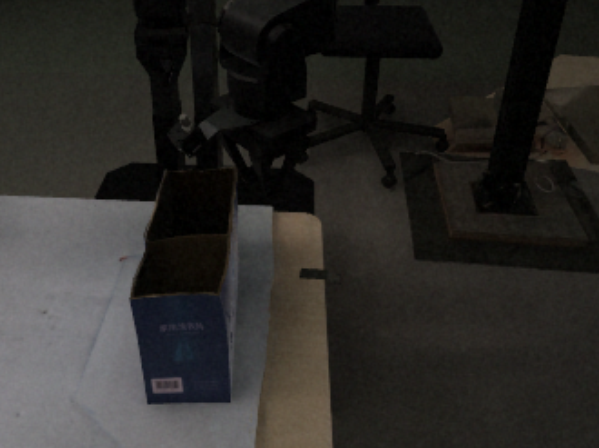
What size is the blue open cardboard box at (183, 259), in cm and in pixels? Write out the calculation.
Real size ~ 28.8 cm
Opposite edges: (183, 170), (183, 402)
Size in the image = 402 - 170 = 232 px
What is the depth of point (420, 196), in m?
2.168
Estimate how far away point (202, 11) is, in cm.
130.0
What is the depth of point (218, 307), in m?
0.648
